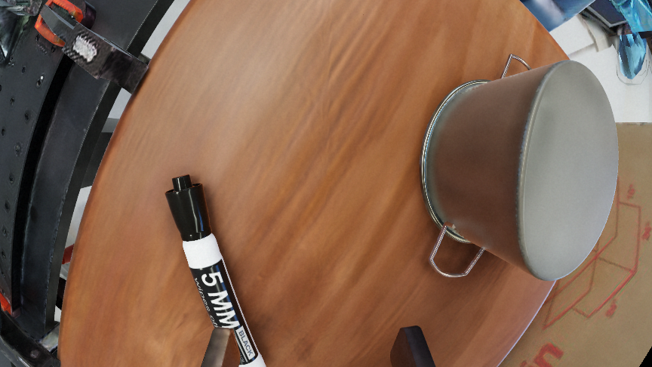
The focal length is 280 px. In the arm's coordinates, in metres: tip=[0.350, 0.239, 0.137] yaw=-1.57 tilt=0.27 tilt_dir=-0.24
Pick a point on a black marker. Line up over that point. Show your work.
Black marker: at (223, 304)
Spot straight below the gripper: (306, 280)
Offset right in the picture ≈ -0.040 m
Offset up in the picture ≈ -0.006 m
Picture right, in the arm's axes = (cos(yaw), sin(yaw)) = (cos(-1.57), sin(-1.57)) = (0.001, -1.000)
Picture up, in the arm's axes = (-sin(yaw), cos(yaw)) = (1.000, 0.001)
Move = offset right × picture right + offset up × picture up = -0.040 × (0.001, -1.000) + (-0.006) × (1.000, 0.001) = (-0.006, 0.040) m
Target = tip + move = (0.350, 0.239) + (-0.006, 0.040) = (0.344, 0.279) m
Distance to move = √((-0.006)² + 0.040²) = 0.040 m
Lined up to begin with (within 0.02 m)? 0.040 ≥ 0.02, so no
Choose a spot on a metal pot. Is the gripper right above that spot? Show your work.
Metal pot: at (481, 156)
Spot straight below the gripper: (306, 280)
Offset right in the picture ≈ 0.061 m
Offset up in the picture ≈ 0.066 m
Picture right, in the arm's axes = (cos(yaw), sin(yaw)) = (cos(-1.57), sin(-1.57)) = (0.001, -1.000)
Picture up, in the arm's axes = (-sin(yaw), cos(yaw)) = (1.000, 0.001)
Move = offset right × picture right + offset up × picture up = 0.061 × (0.001, -1.000) + 0.066 × (1.000, 0.001) = (0.066, -0.061) m
Target = tip + move = (0.350, 0.239) + (0.066, -0.061) = (0.416, 0.178) m
Distance to move = √(0.066² + (-0.061)²) = 0.090 m
Lined up (within 0.02 m)? 0.090 ≥ 0.02, so no
